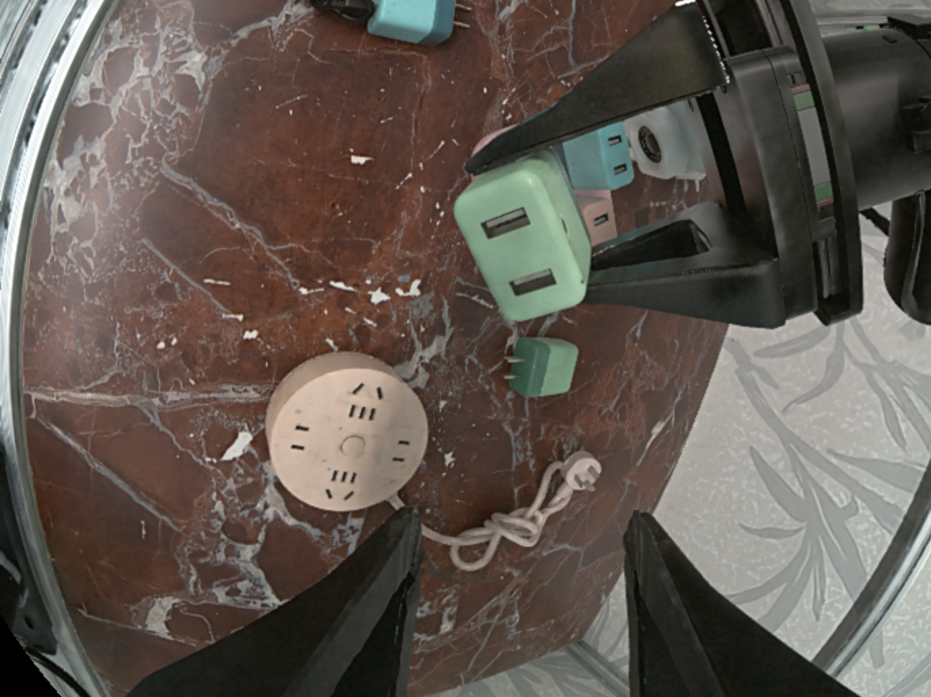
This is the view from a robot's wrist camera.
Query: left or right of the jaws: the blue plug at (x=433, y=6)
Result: Left, that's it.
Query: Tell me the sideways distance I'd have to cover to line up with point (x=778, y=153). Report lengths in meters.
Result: About 0.057 m right.
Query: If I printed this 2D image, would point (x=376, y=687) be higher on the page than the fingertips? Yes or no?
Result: No.
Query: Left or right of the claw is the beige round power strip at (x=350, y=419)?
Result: Left, that's it.
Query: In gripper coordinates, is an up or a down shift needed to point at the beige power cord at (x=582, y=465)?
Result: In gripper coordinates, pointing straight at the beige power cord at (x=582, y=465) requires the gripper to move down.
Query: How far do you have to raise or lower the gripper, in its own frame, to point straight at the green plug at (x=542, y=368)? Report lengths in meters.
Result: The up/down offset of the green plug at (x=542, y=368) from the tool axis, in the gripper's own frame, is 0.076 m down.
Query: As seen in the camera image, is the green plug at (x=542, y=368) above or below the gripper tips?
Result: The green plug at (x=542, y=368) appears above the gripper tips in the camera image.
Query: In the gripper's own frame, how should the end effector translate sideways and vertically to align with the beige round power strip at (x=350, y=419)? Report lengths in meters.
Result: To line the gripper up with the beige round power strip at (x=350, y=419) in its own frame, it should move 0.103 m left and 0.063 m down.
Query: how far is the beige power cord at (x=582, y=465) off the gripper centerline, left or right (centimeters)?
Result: For the beige power cord at (x=582, y=465): 4.7 cm right.
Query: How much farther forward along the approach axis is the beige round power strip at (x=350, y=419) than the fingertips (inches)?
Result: 4.5 in or so.
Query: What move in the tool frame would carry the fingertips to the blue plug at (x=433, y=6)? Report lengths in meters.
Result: Using the gripper's own axes, the move from the fingertips to the blue plug at (x=433, y=6) is 0.058 m left, 0.165 m up and 0.177 m forward.
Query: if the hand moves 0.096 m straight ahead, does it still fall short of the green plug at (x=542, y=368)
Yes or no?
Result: yes
